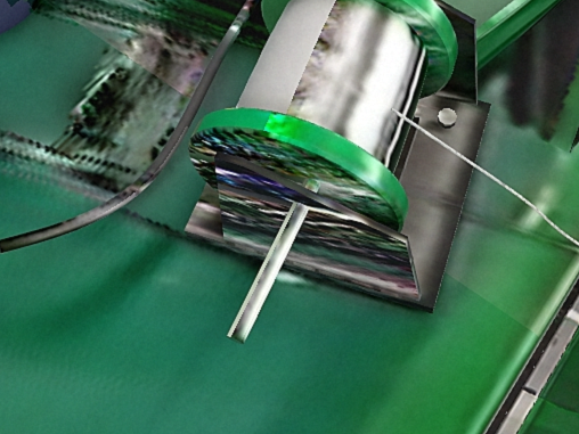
Query: Compare the depth of the spot at pixel x=334, y=65 and the spot at pixel x=160, y=337; which is closer to the camera?
Result: the spot at pixel x=334, y=65
Query: Is the spot at pixel x=80, y=361 at less than 61cm from the camera?
Result: yes
Query: From the camera's point of view, how much farther is the spot at pixel x=186, y=389 than the solder wire reel located at x=364, y=52? Use cm.
Result: 3.6cm
Query: Could you tell me how far apart the spot at pixel x=80, y=361 and the solder wire reel located at x=364, y=52 really are? Use cm.
Result: 13.4cm
Query: Which is closer to where the photo was taken from, the spot at pixel x=376, y=140 or the spot at pixel x=459, y=189?
Result: the spot at pixel x=376, y=140
